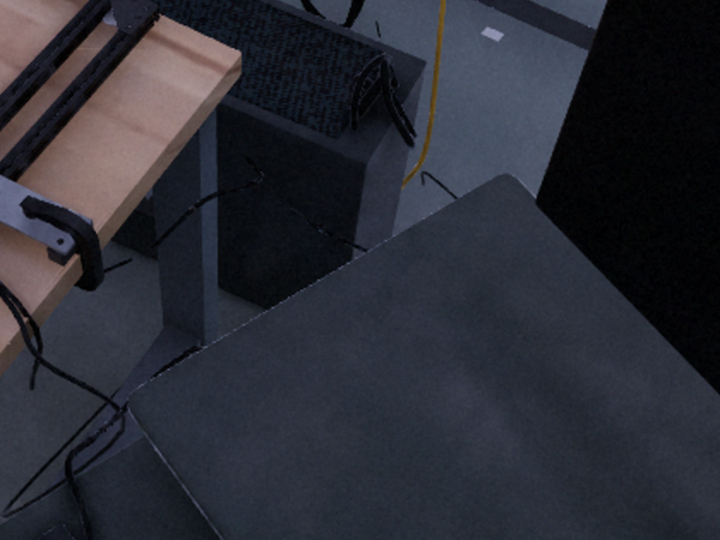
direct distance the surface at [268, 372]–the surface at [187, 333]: 86.3 cm
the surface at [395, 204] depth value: 217.9 cm
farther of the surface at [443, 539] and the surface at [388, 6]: The surface at [388, 6]
